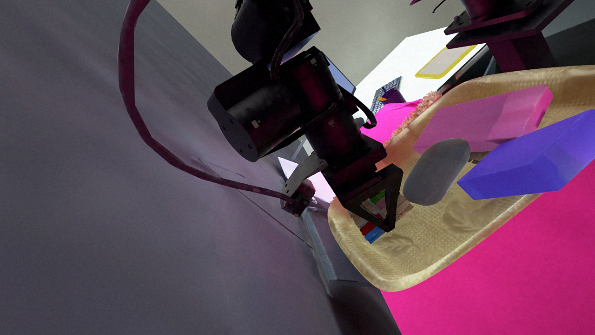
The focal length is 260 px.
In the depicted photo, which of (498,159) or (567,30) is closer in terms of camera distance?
(498,159)

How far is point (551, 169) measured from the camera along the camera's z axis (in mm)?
179

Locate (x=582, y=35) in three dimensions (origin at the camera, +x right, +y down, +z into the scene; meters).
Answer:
(1.106, -0.512, 1.004)

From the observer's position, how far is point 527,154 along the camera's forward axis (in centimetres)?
19.9

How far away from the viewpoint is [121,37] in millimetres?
139

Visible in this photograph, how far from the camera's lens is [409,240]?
0.288m

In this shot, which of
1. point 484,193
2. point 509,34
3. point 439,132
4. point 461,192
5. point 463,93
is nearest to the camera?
point 484,193

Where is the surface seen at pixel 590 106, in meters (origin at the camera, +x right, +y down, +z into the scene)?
(0.284, -0.059, 0.250)

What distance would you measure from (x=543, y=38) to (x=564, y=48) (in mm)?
813

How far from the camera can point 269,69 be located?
265mm

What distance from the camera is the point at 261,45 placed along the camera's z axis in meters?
0.251

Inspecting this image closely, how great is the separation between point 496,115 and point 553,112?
0.054m

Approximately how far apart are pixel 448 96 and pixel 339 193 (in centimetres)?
26.9

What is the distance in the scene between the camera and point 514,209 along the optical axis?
0.203 m

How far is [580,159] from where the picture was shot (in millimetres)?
179

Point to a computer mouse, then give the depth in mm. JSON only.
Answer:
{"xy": [441, 170], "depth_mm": 280}

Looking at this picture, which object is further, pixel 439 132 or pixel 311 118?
pixel 439 132

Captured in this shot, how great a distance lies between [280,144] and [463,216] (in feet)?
0.655
